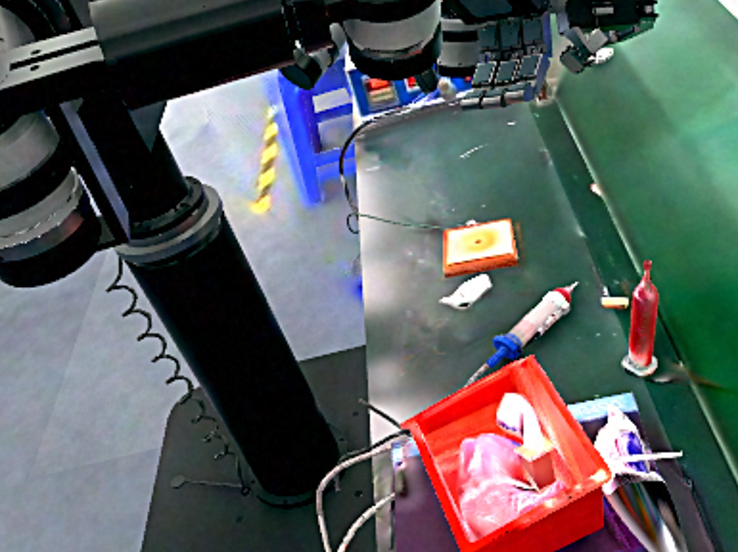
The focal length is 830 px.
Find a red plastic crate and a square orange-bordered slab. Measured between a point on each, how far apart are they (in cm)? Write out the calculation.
Red plastic crate: at (439, 422), depth ≈ 87.7 cm
Square orange-bordered slab: at (487, 240), depth ≈ 118.4 cm
Offset in the image plane ≈ 24.1 cm
Depth offset = 118.4 - 87.7 = 30.7 cm
Total distance = sqrt(offset in the image plane^2 + depth offset^2) = sqrt(24.1^2 + 30.7^2) = 39.0 cm
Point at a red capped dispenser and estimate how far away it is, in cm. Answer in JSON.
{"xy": [635, 365], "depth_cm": 94.2}
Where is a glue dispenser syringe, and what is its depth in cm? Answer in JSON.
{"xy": [528, 334], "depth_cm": 101.7}
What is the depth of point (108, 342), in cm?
268.9
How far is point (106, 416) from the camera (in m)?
2.409
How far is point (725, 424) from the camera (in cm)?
87.0
